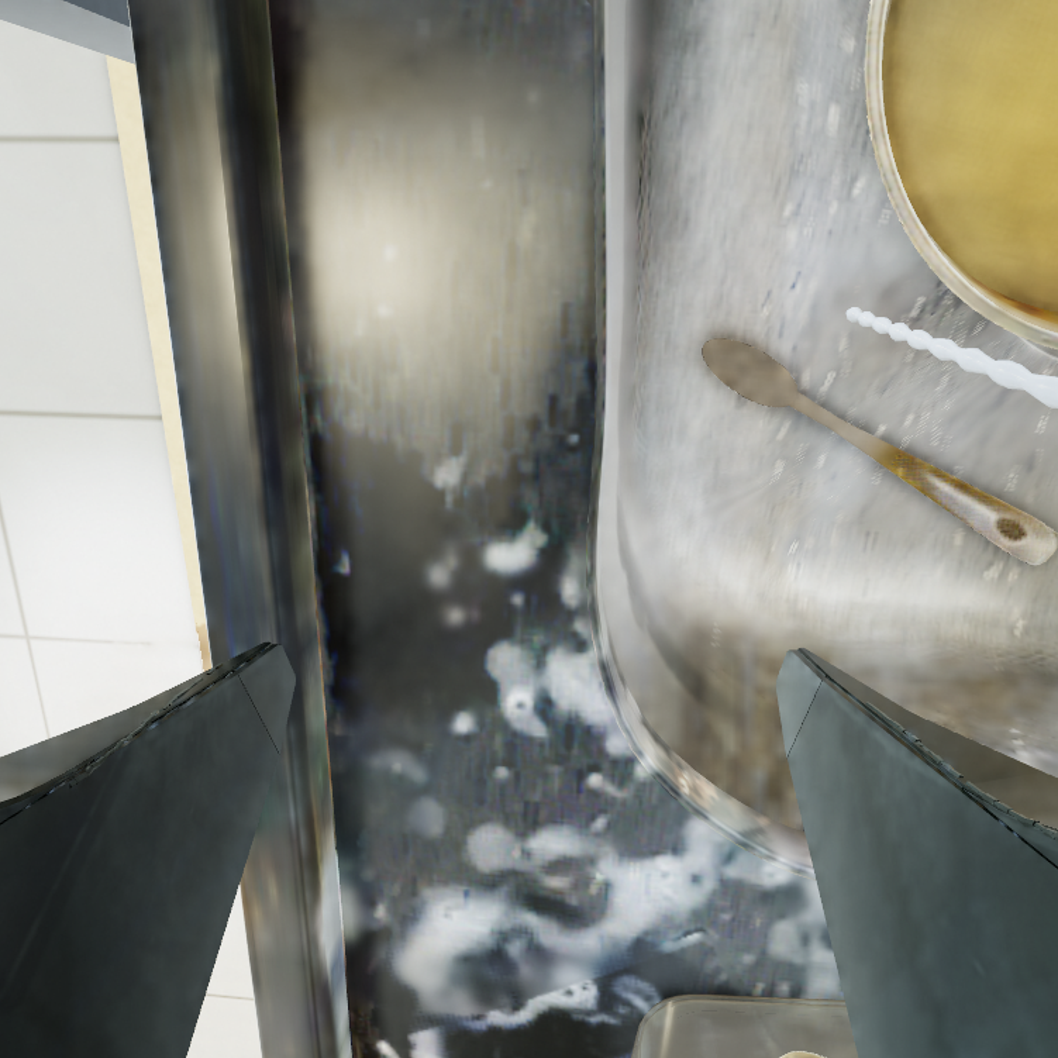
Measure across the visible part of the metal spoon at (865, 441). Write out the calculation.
Real span ~ 18.8 cm
Opposite edges: (703, 344), (1052, 553)
Span in pixels = sqrt((1052 - 703)**2 + (553 - 344)**2) = 407 px
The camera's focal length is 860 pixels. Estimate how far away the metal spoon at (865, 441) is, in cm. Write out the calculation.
Depth = focal length * real span / span in pixels = 860 * 18.8 / 407 = 39.7 cm
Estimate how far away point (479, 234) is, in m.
0.210
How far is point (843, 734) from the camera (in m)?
0.120
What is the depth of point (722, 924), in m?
0.271
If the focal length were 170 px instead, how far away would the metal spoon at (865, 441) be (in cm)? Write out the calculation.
Depth = focal length * real span / span in pixels = 170 * 18.8 / 407 = 7.9 cm
